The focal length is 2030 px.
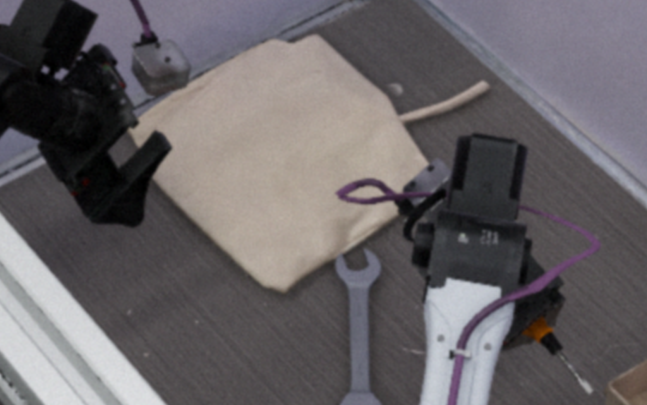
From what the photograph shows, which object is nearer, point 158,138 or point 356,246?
point 158,138

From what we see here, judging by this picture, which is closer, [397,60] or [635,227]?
[635,227]

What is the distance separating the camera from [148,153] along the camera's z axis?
5.928 ft

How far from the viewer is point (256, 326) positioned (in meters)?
2.073

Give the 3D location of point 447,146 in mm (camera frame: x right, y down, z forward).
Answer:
(137, -62, 2254)

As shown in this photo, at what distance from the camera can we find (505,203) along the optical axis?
1.545 metres

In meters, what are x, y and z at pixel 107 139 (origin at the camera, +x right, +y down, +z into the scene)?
(-0.193, -0.056, 1.805)

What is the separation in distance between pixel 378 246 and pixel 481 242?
2.209ft

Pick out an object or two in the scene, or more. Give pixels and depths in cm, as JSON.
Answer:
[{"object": "large grey wrench", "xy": [359, 313], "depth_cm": 208.3}]

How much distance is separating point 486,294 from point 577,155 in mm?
816

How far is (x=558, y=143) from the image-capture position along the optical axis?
226.7 centimetres

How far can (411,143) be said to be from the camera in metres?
2.243

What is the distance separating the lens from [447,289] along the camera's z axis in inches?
57.77

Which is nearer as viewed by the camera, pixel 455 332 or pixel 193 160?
pixel 455 332

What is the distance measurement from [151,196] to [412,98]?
32.9cm

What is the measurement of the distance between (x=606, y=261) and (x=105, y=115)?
0.620 meters

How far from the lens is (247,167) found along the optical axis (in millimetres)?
2200

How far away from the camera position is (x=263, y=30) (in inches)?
95.04
